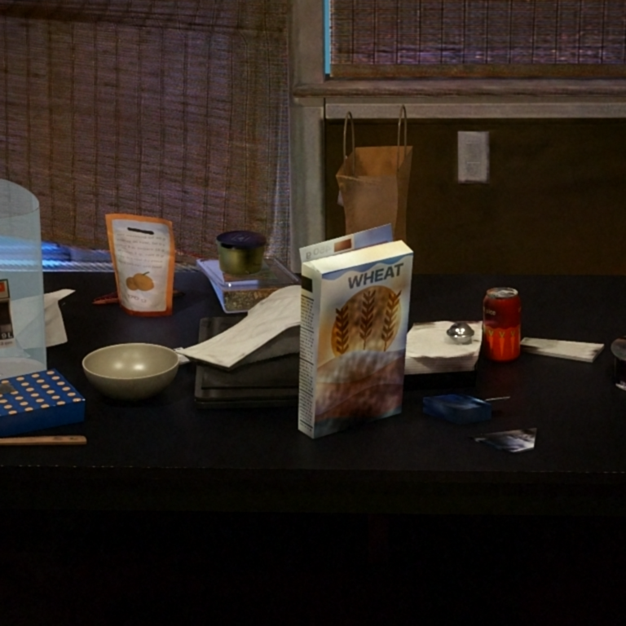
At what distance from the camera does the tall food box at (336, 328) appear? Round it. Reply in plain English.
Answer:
3.3 m, roughly.
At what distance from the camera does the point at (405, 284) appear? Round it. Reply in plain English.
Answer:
3.4 m, roughly.
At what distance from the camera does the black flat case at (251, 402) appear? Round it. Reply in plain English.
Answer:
3.5 m, roughly.
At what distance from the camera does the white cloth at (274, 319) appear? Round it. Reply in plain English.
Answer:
3.7 m, roughly.
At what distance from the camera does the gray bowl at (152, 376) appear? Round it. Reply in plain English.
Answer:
3.5 m, roughly.
